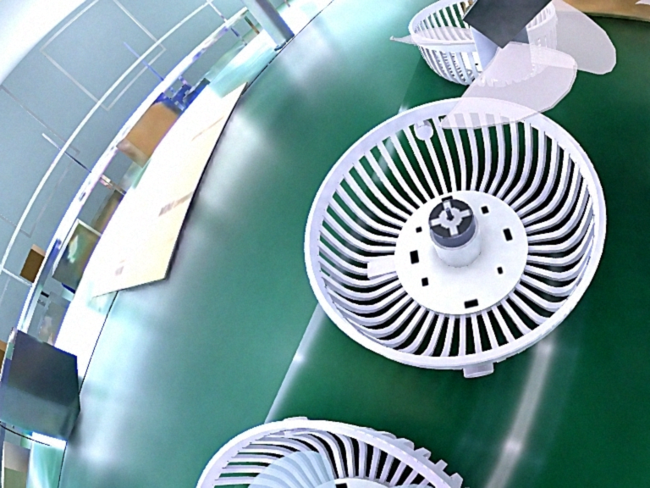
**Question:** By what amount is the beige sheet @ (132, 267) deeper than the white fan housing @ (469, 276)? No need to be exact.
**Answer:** 11 inches

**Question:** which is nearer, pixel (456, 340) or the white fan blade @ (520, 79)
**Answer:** the white fan blade @ (520, 79)

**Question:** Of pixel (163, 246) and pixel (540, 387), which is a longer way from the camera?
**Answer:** pixel (163, 246)

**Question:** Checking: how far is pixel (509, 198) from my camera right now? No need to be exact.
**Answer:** 7 inches

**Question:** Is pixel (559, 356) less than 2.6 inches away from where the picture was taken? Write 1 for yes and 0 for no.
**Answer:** 0

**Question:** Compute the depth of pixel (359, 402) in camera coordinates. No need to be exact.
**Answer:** 6 inches

